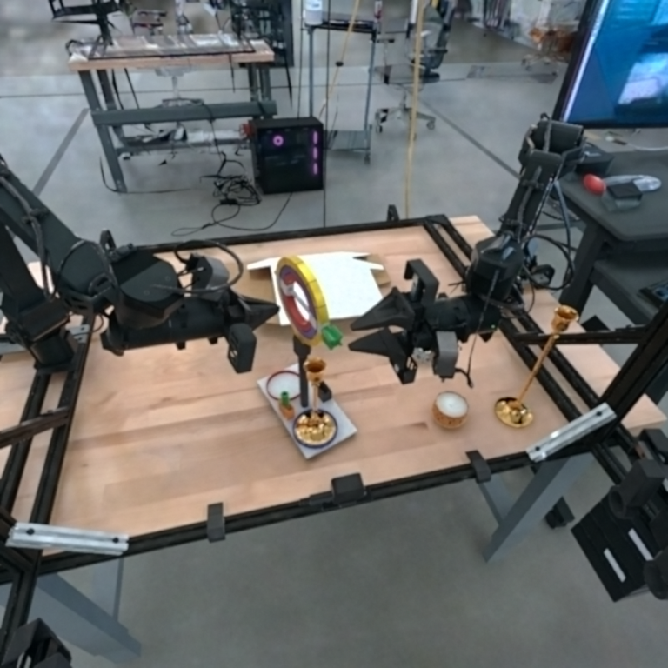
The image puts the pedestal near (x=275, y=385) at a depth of 78.0 centimetres.
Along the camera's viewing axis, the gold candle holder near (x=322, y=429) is 70.3 centimetres out.
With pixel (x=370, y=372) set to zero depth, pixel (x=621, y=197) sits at 17.9 centimetres.
